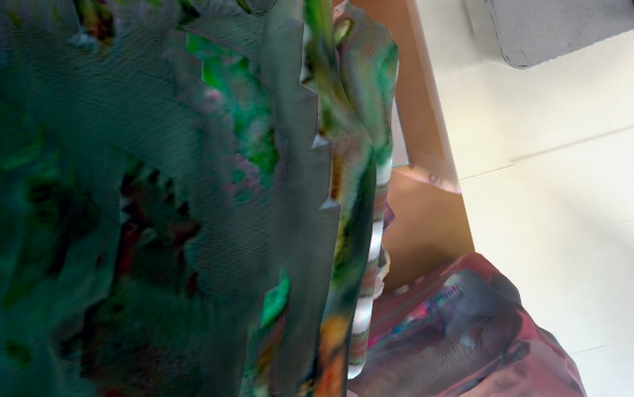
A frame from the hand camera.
Q: How much distance separates the camera from the spot at <119, 346>?
A: ~0.120 m
Q: Find the distance between the spot at <8, 58> and the spot at <37, 303>.
A: ~0.056 m
Q: Distance of the spot at <229, 204> from the lens?
A: ~0.132 m
